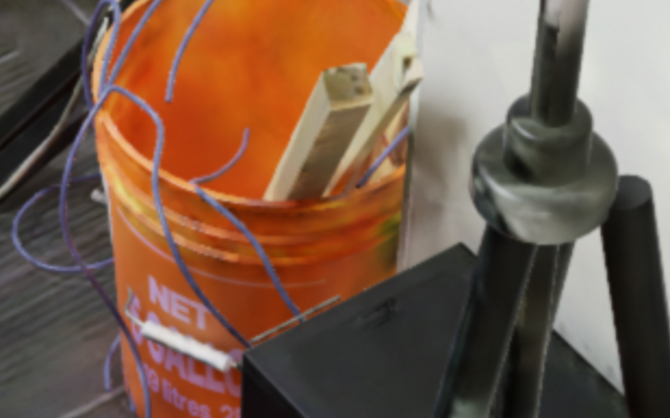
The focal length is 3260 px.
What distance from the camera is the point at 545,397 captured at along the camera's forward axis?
2.406 meters

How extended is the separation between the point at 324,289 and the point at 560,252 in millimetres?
1118

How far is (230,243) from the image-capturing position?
2.715 metres

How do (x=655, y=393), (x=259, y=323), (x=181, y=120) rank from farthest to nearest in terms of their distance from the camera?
1. (x=181, y=120)
2. (x=259, y=323)
3. (x=655, y=393)

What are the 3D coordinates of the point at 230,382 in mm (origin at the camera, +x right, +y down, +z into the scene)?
(-91, 152, 2849)

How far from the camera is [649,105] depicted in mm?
2263

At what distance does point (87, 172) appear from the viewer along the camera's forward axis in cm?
322.1

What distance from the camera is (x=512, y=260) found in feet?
5.184

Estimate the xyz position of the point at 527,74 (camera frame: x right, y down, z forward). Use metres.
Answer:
(0.140, -0.098, 2.372)

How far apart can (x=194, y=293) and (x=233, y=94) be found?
0.263 metres

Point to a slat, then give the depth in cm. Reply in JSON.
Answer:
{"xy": [306, 174], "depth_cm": 260.3}

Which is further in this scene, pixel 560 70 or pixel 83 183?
pixel 83 183

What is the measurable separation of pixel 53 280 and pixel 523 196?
1603 mm

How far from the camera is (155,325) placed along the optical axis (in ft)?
9.284

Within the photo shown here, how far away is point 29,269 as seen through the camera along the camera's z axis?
3122 millimetres

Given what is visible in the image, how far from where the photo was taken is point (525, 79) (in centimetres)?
237.7

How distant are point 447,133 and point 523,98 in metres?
0.941
